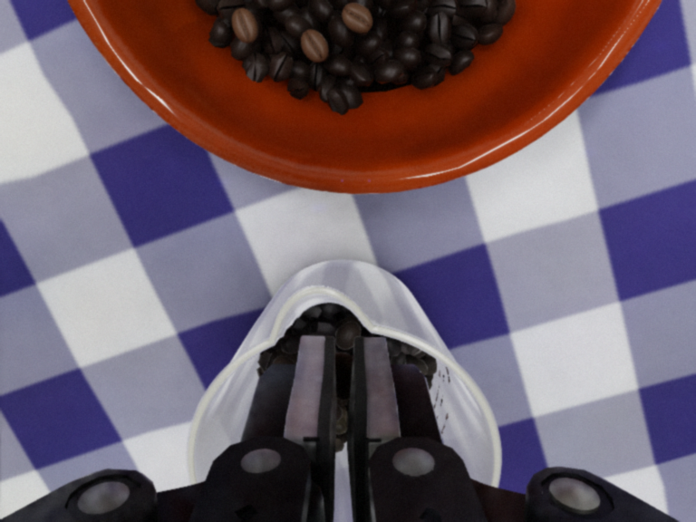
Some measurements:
Query: How do the spot at pixel (387,504) and the coffee bean near (312,47) compare, which is closer to the camera?
Result: That's the spot at pixel (387,504).
Query: Tell me how far into the scene the spot at pixel (361,482) sits, measured from the camera. I need it in millimetres.
Result: 80 mm or so.
Query: How far is the spot at pixel (329,499) away from the coffee bean near (312,47), in millimetres?
Result: My estimate is 136 mm.
Query: Estimate depth: the spot at pixel (61,232). I need it in millimetres.
Result: Roughly 218 mm.
Query: Find how much deeper the spot at pixel (381,122) is than the spot at pixel (149,501) in this image. I need it in millimetres.
Result: 117 mm more distance.
Query: Using depth, how far is the spot at pixel (9,386) from the spot at pixel (387,504), in millimetres?
Result: That's roughly 231 mm.
